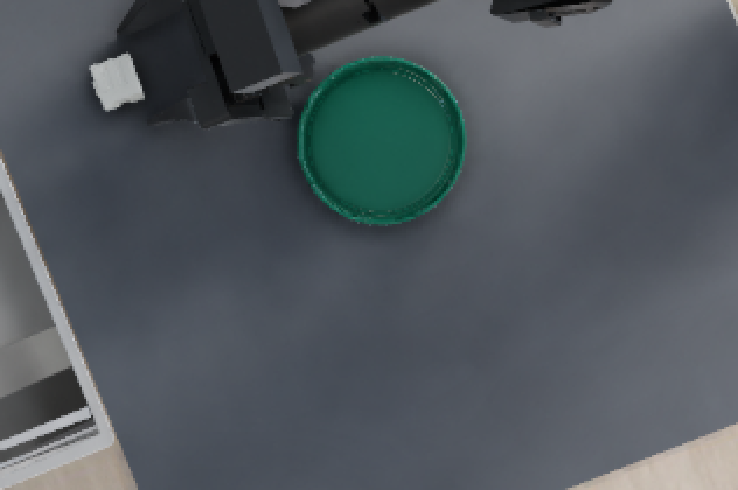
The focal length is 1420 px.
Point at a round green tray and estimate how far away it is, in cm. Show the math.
Position in the image: (407, 131)
Endpoints: (296, 140), (467, 140)
Apparent size = 467 − 296 = 171 px
Actual size ≈ 9.3 cm
Distance from the camera = focal length × actual size ÷ apparent size = 1420 × 9.3 ÷ 171 = 77.2 cm
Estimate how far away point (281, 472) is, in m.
0.78
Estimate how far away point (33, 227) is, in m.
0.79
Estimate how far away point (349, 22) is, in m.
0.67
